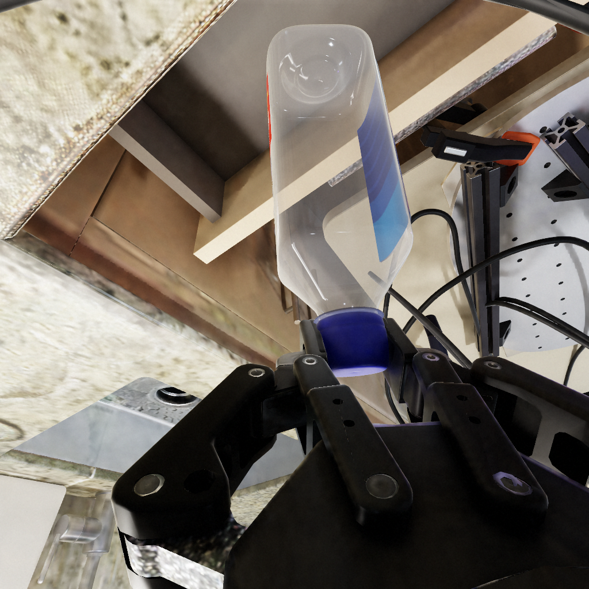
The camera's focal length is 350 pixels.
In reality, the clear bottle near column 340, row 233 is 2.3 in wide.
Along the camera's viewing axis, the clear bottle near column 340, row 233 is 5.6 in out.
